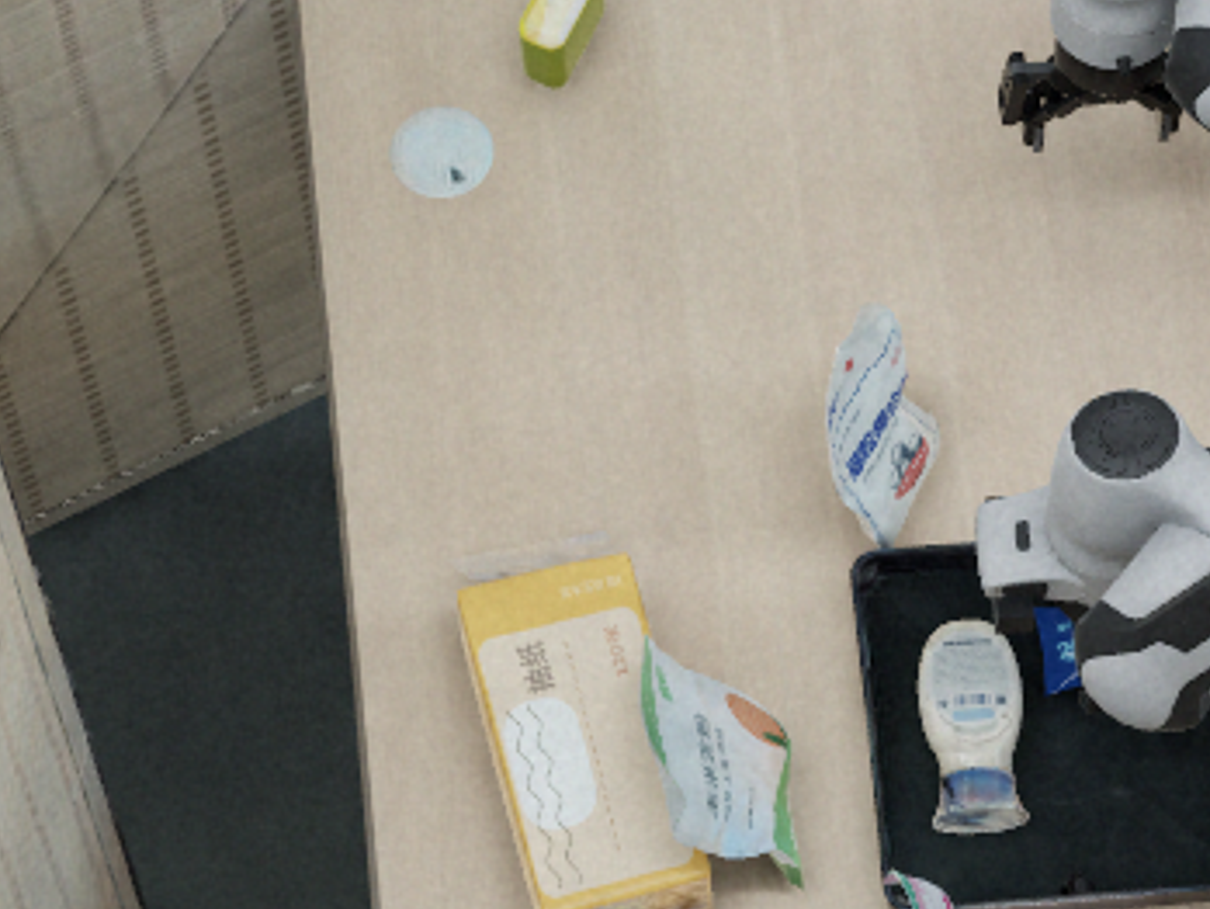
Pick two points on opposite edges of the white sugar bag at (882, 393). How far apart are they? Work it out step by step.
Real size ≈ 17.7 cm
Edge pixels: (882, 305), (882, 547)
Size in pixels = 547 − 305 = 242 px
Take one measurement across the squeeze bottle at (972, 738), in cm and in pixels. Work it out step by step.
Real size ≈ 15.1 cm
Edge pixels: (966, 621), (978, 832)
Size in pixels = √((978 − 966)² + (832 − 621)²) = 211 px
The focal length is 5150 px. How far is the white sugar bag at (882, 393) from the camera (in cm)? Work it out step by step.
Distance = focal length × real size / size in pixels = 5150 × 17.7 / 242 = 376.7 cm
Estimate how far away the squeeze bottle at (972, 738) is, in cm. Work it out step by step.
Distance = focal length × real size / size in pixels = 5150 × 15.1 / 211 = 368.6 cm
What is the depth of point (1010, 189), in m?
3.809
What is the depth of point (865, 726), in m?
3.628
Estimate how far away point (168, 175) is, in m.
4.080
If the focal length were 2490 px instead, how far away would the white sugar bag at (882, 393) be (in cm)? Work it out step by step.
Distance = focal length × real size / size in pixels = 2490 × 17.7 / 242 = 182.1 cm
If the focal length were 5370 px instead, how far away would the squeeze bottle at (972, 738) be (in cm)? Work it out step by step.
Distance = focal length × real size / size in pixels = 5370 × 15.1 / 211 = 384.3 cm
